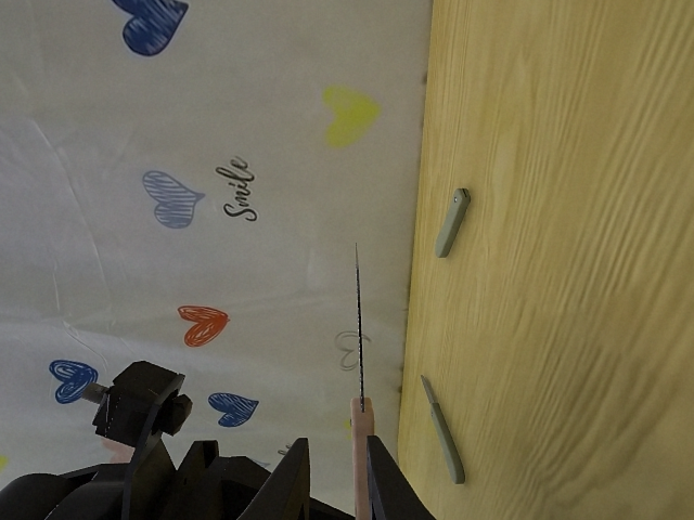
- Which do the jaws come closer to, the green folding knife at pixel x=449, y=231 or the pink folding knife at pixel x=365, y=418? Answer in JSON.
- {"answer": "pink folding knife"}
- Say whether the arm needs to shift left or right to align with point x=526, y=270. Answer in JSON.
- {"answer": "right"}
- Point x=686, y=256: nearer than 81 millimetres to the end effector's fingertips? Answer in JSON.
- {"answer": false}
- Shift needed to aim at point x=63, y=480, excluding any forward motion in mm? Answer in JSON. Count left and up as positive.
- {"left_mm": 157, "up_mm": -94}
